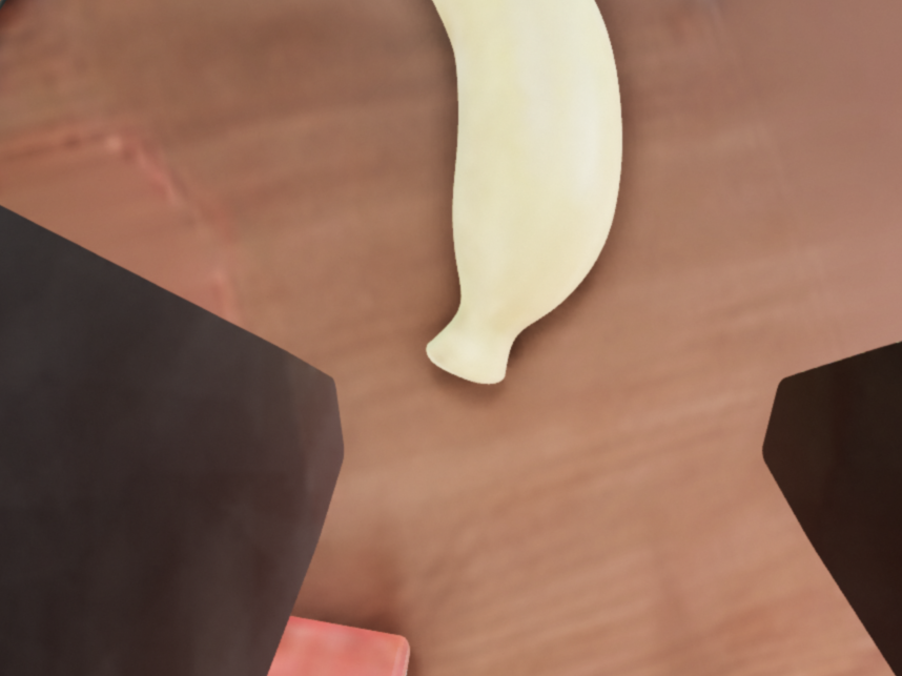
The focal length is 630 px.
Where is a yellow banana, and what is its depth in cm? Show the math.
Location: (533, 254)
Endpoints: (457, 142), (622, 136)
Size in pixels = √((622 − 457)² + (142 − 136)²) = 165 px
Actual size ≈ 3.1 cm
Distance from the camera = focal length × actual size ÷ size in pixels = 630 × 3.1 ÷ 165 = 11.8 cm
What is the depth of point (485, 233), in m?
0.114
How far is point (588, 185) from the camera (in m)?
0.112
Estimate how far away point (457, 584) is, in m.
0.134
